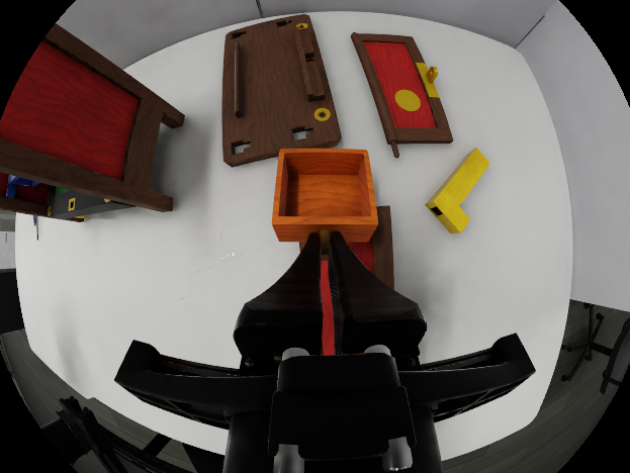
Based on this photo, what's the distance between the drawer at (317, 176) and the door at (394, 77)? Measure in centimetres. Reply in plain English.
The straight-line distance between the drawer at (317, 176) and the door at (394, 77) is 14.4 cm.
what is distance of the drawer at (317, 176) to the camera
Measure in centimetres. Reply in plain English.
The estimated depth of the drawer at (317, 176) from the camera is 15.1 cm.
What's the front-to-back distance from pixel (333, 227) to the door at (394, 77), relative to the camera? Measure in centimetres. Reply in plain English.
Compared with pixel (333, 227), the door at (394, 77) is farther from the lens by 6.6 cm.
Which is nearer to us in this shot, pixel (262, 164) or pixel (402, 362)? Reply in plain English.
Of pixel (402, 362) and pixel (262, 164), the one nearer the lens is pixel (402, 362).
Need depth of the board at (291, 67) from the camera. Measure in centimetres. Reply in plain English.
In camera coordinates, the board at (291, 67) has a depth of 18.7 cm.
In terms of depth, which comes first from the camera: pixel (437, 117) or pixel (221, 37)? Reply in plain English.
Checking pixel (437, 117) against pixel (221, 37), the one with less depth is pixel (437, 117).
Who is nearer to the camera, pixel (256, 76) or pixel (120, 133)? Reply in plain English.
Of the two, pixel (256, 76) and pixel (120, 133), the one nearest the camera is pixel (120, 133).
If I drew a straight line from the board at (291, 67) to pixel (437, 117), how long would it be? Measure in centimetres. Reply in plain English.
The board at (291, 67) and pixel (437, 117) sit about 15.0 cm from each other.
